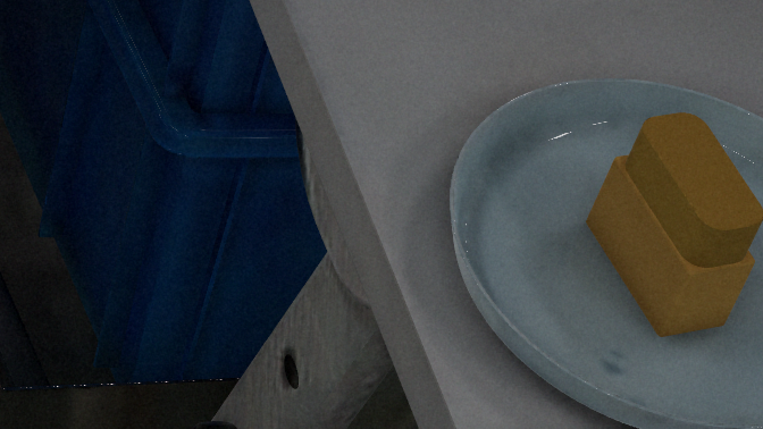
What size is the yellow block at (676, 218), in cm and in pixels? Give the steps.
Actual span ≈ 7.2 cm
Edges: (631, 148), (732, 307)
Apparent span = √((732 − 631)² + (307 − 148)²) = 188 px
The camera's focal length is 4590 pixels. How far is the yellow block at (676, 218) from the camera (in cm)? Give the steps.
Depth = focal length × actual span / apparent span = 4590 × 7.2 / 188 = 175.8 cm
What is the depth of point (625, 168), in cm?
174.8
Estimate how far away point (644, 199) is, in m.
1.74
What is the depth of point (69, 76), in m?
2.25
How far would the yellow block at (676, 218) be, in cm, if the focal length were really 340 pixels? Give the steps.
Depth = focal length × actual span / apparent span = 340 × 7.2 / 188 = 13.0 cm
